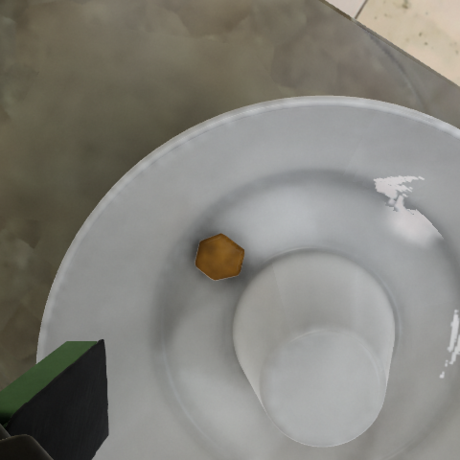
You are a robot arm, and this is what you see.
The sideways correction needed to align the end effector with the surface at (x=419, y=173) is 4.9 centimetres to the right.
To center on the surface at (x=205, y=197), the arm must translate left.
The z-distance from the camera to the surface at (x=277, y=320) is 18.3 centimetres.
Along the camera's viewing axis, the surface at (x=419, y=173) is 20.0 centimetres out.
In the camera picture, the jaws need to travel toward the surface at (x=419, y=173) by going up.
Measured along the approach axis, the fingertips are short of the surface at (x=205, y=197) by 8.4 centimetres.
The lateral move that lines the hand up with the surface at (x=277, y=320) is 0.5 centimetres to the left.
